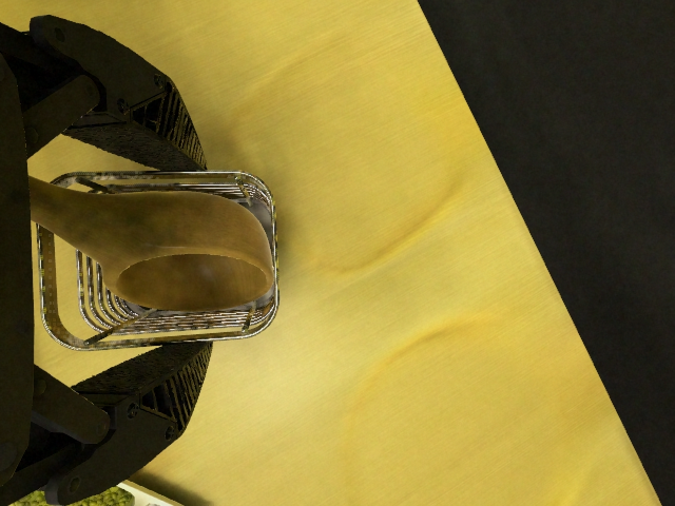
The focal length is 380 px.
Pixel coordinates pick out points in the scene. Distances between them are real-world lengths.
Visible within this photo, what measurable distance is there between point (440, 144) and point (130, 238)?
0.813 feet

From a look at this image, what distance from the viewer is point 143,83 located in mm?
128

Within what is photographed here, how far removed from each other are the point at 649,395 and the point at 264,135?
26.42 inches

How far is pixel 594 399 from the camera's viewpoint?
0.338 metres

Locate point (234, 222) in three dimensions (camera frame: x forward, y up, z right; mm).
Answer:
(193, 15, -52)

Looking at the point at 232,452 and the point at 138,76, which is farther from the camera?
the point at 232,452

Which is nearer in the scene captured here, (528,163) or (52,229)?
(52,229)

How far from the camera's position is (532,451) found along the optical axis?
328 millimetres

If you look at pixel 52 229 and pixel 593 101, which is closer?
pixel 52 229

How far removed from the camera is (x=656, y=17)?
0.903 feet

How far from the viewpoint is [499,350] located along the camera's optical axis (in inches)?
12.75

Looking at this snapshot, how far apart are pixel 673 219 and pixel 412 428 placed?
326 millimetres

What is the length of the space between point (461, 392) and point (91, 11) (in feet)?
1.345

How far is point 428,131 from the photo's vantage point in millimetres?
316

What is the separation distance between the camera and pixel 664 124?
0.319 m

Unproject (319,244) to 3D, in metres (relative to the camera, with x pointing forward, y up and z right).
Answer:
(0.301, 0.007, -0.015)

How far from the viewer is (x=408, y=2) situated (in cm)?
31.4
